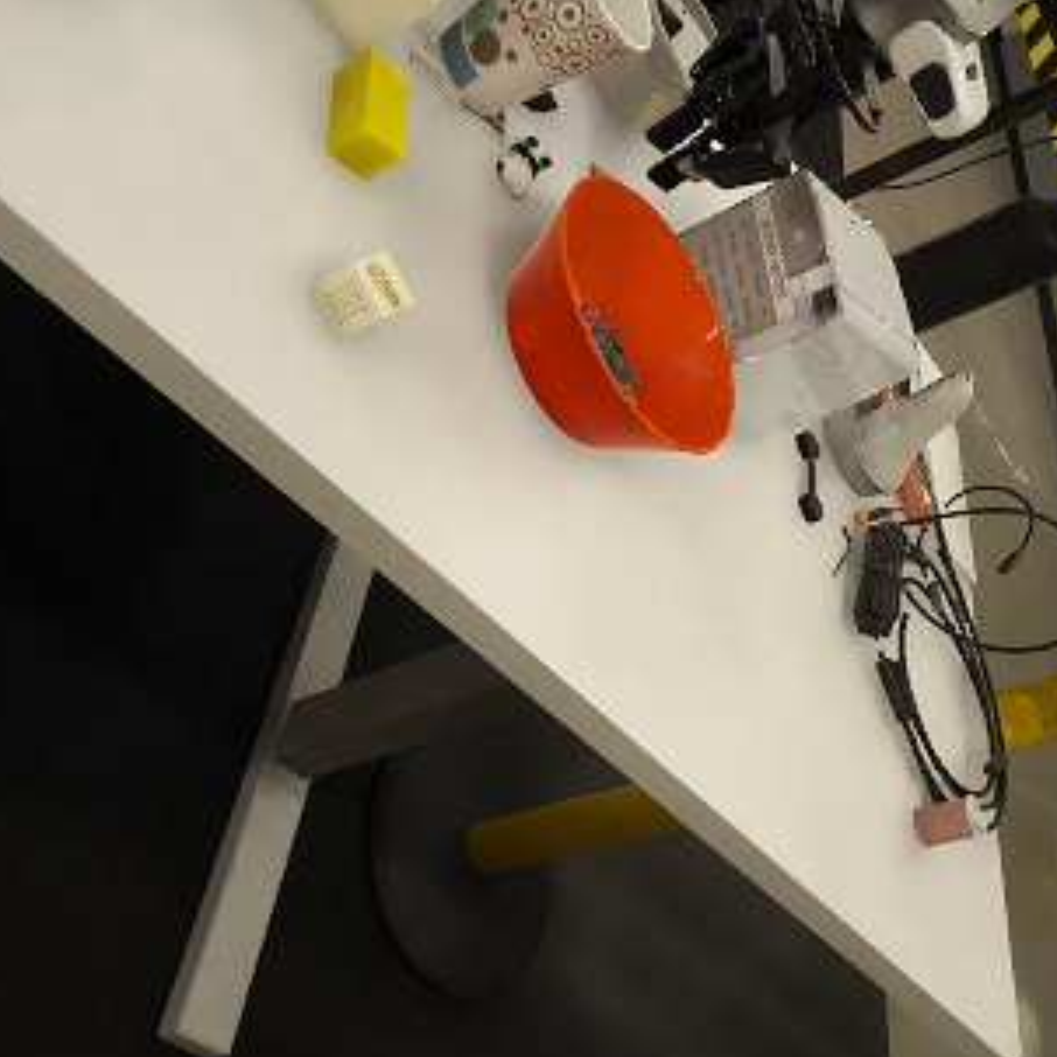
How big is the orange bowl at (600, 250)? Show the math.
Physical size ≈ 14.4 cm
Opposite edges: (556, 215), (674, 451)
Size in the image = √((674 - 556)² + (451 - 215)²) = 264 px
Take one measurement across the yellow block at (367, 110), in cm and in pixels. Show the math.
Physical size ≈ 7.1 cm
Opposite edges: (364, 180), (371, 45)
Size in the image = √((371 - 364)² + (180 - 45)²) = 135 px
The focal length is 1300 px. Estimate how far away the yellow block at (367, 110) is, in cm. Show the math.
Distance = focal length × physical size / size in the image = 1300 × 7.1 / 135 = 68.4 cm
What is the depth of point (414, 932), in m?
1.551
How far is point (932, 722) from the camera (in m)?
1.081
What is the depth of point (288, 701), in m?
1.508
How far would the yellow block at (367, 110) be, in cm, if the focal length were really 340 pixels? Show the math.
Distance = focal length × physical size / size in the image = 340 × 7.1 / 135 = 17.9 cm
